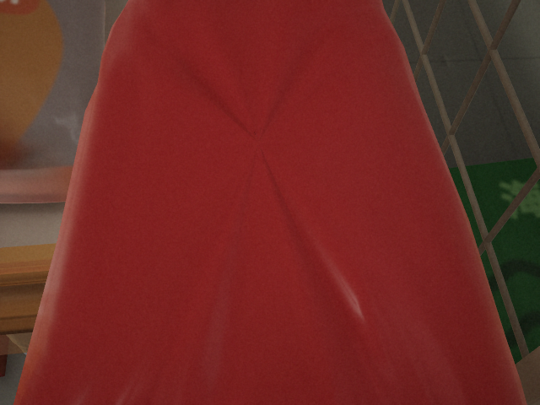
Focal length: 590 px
the surface at [29, 152] camera distance - 25 cm.
the surface at [421, 235] z-depth - 7 cm.
the surface at [92, 318] distance to camera - 6 cm.
the surface at [429, 223] camera distance - 7 cm.
the surface at [190, 209] depth from viewpoint - 6 cm.
the surface at [190, 209] → the surface at [351, 45] length - 4 cm.
the surface at [531, 272]/the surface at [351, 45] farther from lens - The surface at [531, 272].
